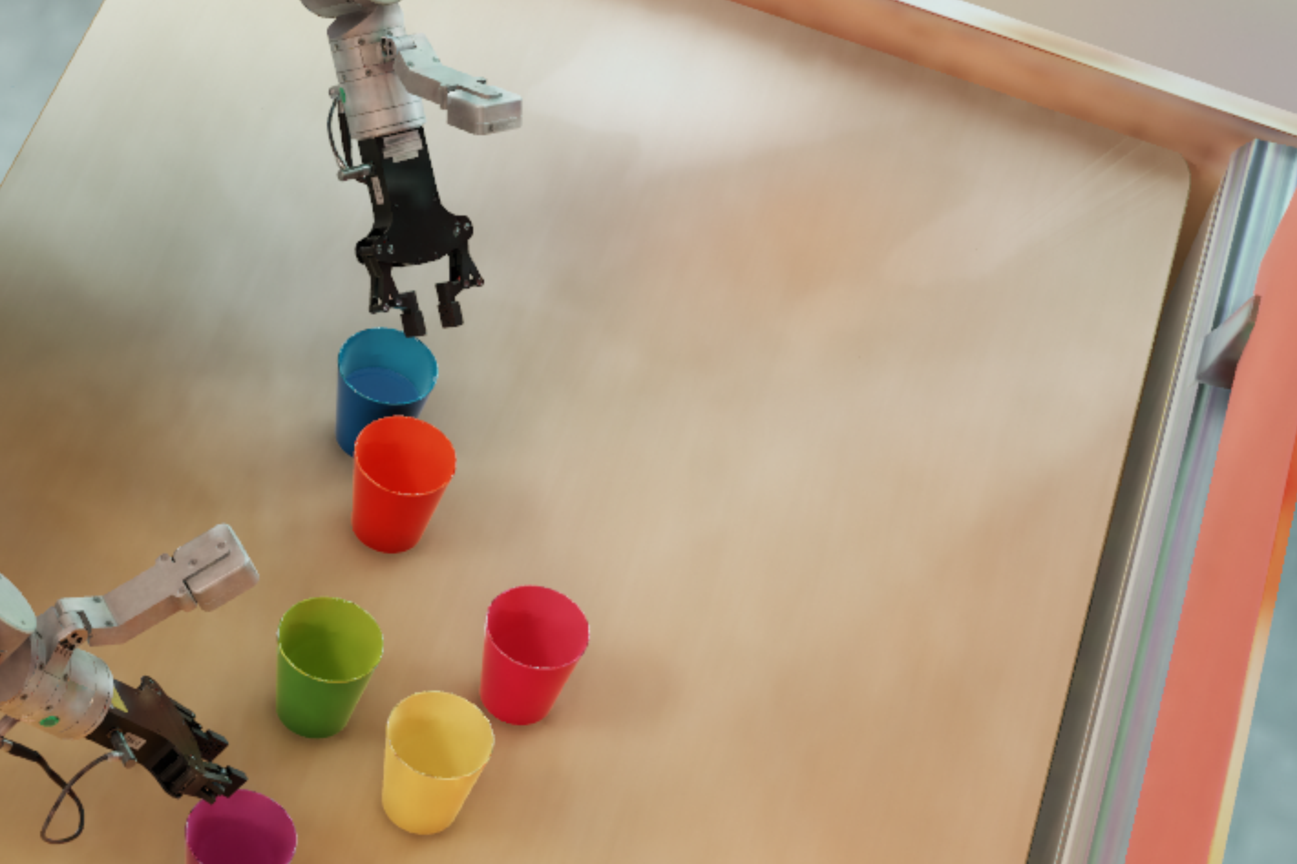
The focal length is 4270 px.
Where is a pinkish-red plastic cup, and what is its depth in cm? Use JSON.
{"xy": [514, 687], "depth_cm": 299.5}
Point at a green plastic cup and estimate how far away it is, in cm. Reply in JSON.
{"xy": [342, 640], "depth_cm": 299.7}
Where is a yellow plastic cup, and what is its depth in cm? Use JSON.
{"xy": [424, 751], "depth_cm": 297.6}
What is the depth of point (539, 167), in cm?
341.3
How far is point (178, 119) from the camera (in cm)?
336.9
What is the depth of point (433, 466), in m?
3.11
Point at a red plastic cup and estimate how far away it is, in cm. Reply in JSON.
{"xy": [402, 470], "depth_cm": 313.1}
